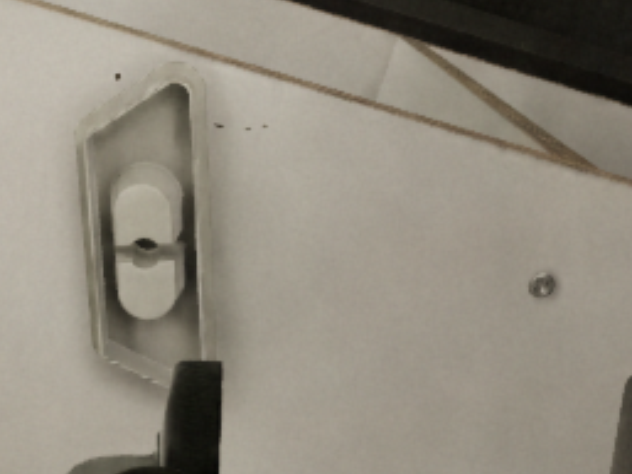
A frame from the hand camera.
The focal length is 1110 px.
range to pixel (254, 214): 30 centimeters.
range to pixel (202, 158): 29 centimeters.
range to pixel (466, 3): 113 centimeters.
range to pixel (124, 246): 30 centimeters.
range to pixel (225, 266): 31 centimeters.
